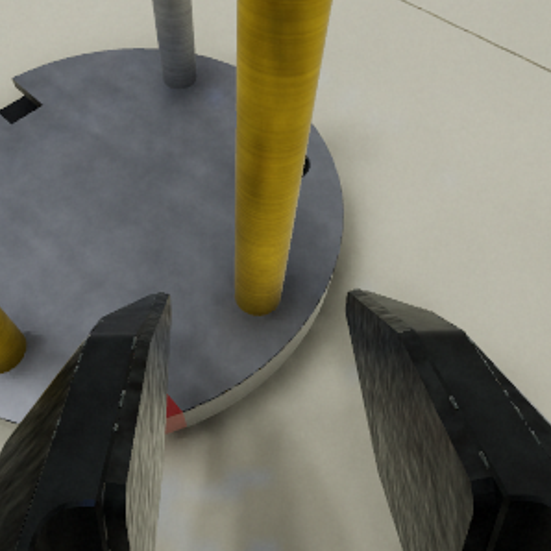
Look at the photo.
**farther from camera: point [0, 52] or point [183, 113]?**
Point [0, 52]

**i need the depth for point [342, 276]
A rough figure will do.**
16 centimetres

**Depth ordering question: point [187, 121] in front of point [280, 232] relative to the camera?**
Nope

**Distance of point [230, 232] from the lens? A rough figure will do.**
14 centimetres

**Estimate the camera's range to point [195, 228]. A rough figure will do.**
14 centimetres

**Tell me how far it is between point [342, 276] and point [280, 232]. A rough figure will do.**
6 centimetres

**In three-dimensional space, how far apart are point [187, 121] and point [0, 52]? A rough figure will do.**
10 centimetres

